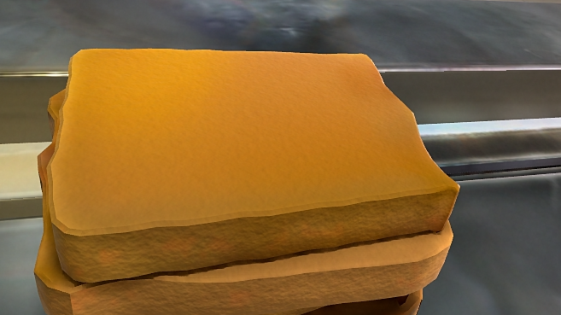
How much jaw opening does the toast slice at 131,120 require? Tell me briefly. Answer: Probably around 8.0cm.
Give the depth of the toast slice at 131,120 relative to the camera. Tell me briefly. Answer: It's 11.4cm away.
